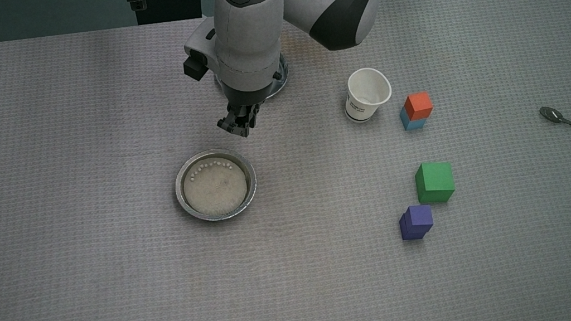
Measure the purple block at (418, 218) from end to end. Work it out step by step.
True size: about 4.6 cm
Edges: (418, 205), (419, 232)
Size in pixels = sqrt((419 - 418)^2 + (232 - 205)^2) = 27 px
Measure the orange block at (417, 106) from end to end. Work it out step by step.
True size: about 4.9 cm
Edges: (405, 109), (431, 103)
Size in pixels = sqrt((431 - 405)^2 + (109 - 103)^2) = 27 px
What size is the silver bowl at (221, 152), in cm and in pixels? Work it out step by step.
True size: about 13.6 cm
Edges: (175, 184), (256, 184)
Size in pixels = 256 - 175 = 81 px
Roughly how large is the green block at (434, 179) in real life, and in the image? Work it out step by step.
True size: about 7.1 cm
Edges: (434, 162), (435, 202)
Size in pixels = sqrt((435 - 434)^2 + (202 - 162)^2) = 40 px
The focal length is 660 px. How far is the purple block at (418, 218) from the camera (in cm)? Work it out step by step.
Distance from the camera = focal length * true size / size in pixels = 660 * 4.6 / 27 = 112.4 cm
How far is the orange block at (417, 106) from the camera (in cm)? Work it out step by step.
Distance from the camera = focal length * true size / size in pixels = 660 * 4.9 / 27 = 119.8 cm
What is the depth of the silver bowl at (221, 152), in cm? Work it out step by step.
Distance from the camera = focal length * true size / size in pixels = 660 * 13.6 / 81 = 110.8 cm
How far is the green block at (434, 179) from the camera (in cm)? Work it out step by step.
Distance from the camera = focal length * true size / size in pixels = 660 * 7.1 / 40 = 117.2 cm
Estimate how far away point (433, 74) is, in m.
1.29
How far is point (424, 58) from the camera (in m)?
1.30
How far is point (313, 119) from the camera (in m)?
1.23
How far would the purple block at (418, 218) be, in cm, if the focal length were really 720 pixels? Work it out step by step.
Distance from the camera = focal length * true size / size in pixels = 720 * 4.6 / 27 = 122.7 cm
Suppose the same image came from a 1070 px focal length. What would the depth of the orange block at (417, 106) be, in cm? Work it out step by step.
Distance from the camera = focal length * true size / size in pixels = 1070 * 4.9 / 27 = 194.2 cm
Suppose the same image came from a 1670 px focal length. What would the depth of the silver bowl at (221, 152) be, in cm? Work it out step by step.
Distance from the camera = focal length * true size / size in pixels = 1670 * 13.6 / 81 = 280.4 cm
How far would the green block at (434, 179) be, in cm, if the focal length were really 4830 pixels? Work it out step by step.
Distance from the camera = focal length * true size / size in pixels = 4830 * 7.1 / 40 = 857.3 cm
